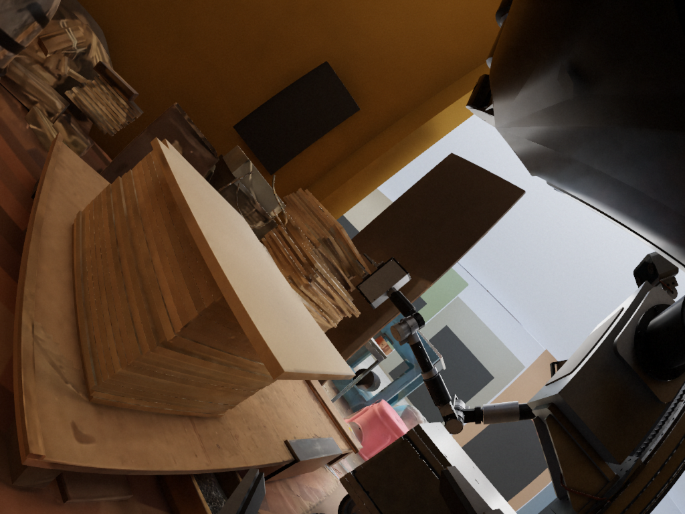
(1) What's the straight distance from the tan panel @ x=291, y=357 over to pixel x=603, y=376 in cm? Format: JSON
Solution: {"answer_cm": 51.0}
(2) Give me the depth of the board @ x=144, y=161. Measure in cm. Format: JSON
Solution: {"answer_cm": 44.1}
(3) The tan panel @ x=291, y=357 is how far from the camera in cm? Format: JSON
Solution: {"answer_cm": 25.6}
(4) At what distance from the camera does pixel x=564, y=496 appear in cm? Format: JSON
Solution: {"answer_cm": 47.6}
(5) Say which is nearer to the lens: pixel x=603, y=376 or pixel x=79, y=476. Format: JSON
Solution: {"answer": "pixel x=79, y=476"}
(6) pixel x=264, y=96 further from lens than pixel x=601, y=39
Format: JSON
Solution: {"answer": true}
(7) What is the distance between the camera and pixel x=319, y=182 in cm? Format: JSON
Solution: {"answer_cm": 136.1}
(8) Please tell me the depth of pixel x=398, y=139 as seen from the camera. Measure in cm. Format: JSON
Solution: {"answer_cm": 134.3}
